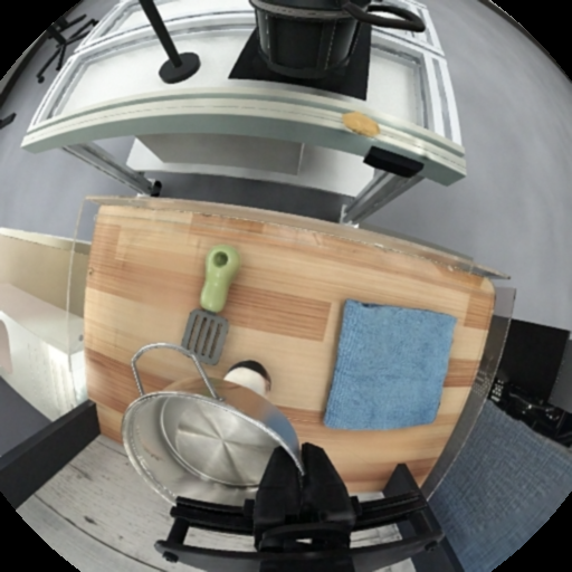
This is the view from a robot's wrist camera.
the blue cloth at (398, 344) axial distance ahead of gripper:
2.7 inches
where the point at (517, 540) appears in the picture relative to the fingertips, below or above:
Below
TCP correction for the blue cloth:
Right by 3.2 inches, up by 1.5 inches
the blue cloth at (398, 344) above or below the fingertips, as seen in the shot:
Above
